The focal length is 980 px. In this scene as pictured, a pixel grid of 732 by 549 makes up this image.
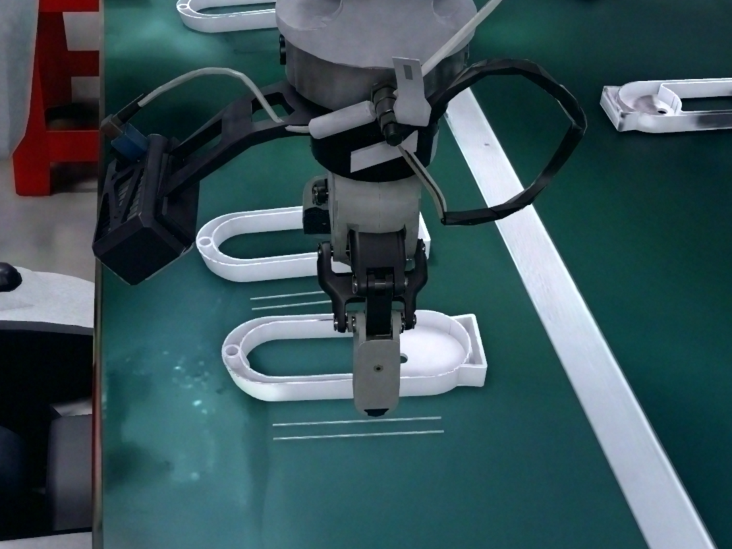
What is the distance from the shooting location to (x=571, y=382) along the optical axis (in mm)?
648

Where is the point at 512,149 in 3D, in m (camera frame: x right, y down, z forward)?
(0.130, -0.111, 0.867)

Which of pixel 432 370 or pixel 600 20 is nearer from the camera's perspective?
pixel 432 370

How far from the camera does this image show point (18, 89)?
29.29 inches

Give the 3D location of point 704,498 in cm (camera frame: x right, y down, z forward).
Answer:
(20.6, 13.6, 59.4)

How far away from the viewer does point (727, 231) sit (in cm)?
79.2

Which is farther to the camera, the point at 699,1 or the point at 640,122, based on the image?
the point at 699,1

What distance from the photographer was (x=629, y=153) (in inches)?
34.25

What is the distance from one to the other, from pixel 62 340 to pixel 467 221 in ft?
2.892

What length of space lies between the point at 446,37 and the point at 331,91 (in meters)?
0.049

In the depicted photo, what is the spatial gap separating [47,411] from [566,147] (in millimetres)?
982

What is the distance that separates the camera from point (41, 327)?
46.09 inches

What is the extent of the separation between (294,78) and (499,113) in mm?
538

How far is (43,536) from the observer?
0.960 meters

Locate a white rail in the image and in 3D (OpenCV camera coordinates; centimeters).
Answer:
[539, 274], at (12.9, 0.0, 72.6)

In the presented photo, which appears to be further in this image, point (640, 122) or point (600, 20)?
point (600, 20)

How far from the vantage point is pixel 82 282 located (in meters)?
1.264

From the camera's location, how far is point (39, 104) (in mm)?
1809
